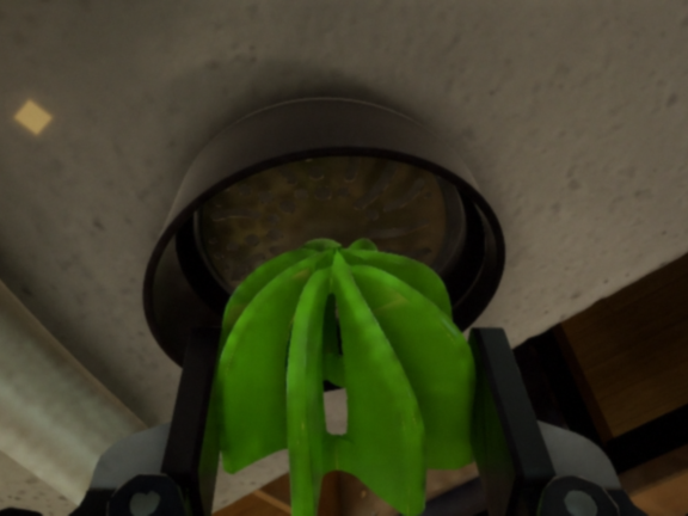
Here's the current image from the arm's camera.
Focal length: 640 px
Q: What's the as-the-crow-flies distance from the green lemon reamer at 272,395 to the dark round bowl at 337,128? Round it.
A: 2 inches
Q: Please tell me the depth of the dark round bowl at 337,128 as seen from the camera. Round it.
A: 5 inches
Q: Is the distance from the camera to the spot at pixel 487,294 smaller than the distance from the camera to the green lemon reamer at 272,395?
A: no
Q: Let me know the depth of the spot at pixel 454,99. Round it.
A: 6 inches
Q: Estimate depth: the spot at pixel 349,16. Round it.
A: 6 inches
